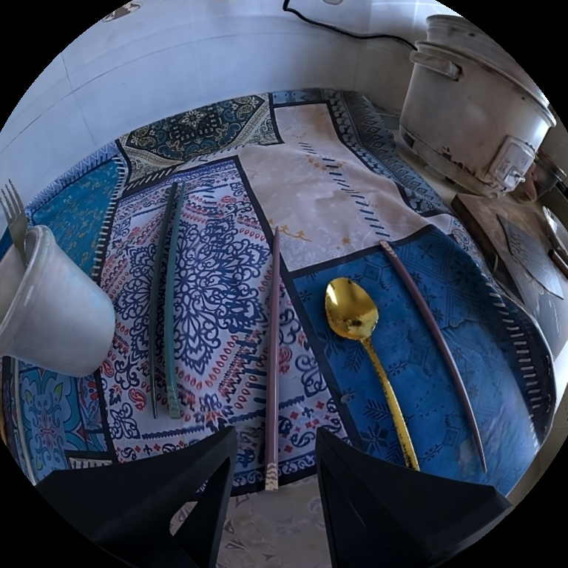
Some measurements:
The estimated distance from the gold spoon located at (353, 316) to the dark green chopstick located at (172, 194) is 21.9 cm.
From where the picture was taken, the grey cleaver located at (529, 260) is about 16.4 cm away.
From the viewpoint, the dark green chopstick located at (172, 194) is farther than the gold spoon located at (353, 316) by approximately 5.5 cm.
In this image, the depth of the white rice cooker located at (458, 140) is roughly 19.0 cm.
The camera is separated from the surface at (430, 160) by 25.1 cm.
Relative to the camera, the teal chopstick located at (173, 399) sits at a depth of 11.9 cm.
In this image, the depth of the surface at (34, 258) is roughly 6.6 cm.
